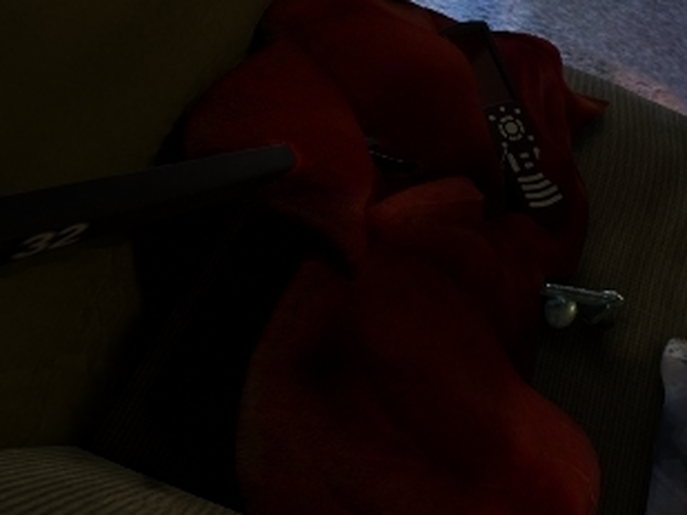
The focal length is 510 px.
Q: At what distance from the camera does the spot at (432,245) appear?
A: 340 millimetres
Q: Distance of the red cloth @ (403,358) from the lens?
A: 319 millimetres
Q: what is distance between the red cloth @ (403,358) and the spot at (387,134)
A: 185 millimetres
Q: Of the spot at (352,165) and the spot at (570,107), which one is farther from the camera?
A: The spot at (570,107)
